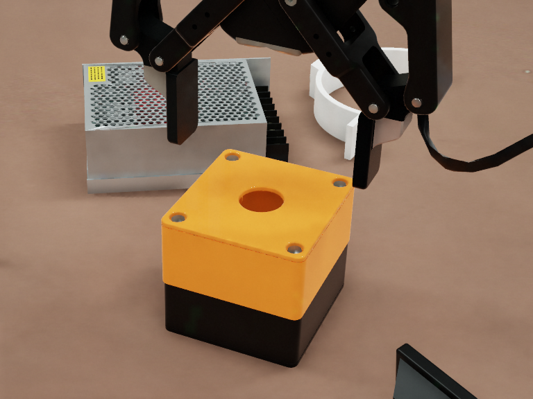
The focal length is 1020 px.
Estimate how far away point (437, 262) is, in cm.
56.9
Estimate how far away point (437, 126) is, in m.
0.704
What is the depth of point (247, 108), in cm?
62.5
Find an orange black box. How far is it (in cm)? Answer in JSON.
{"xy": [229, 228], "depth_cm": 47.2}
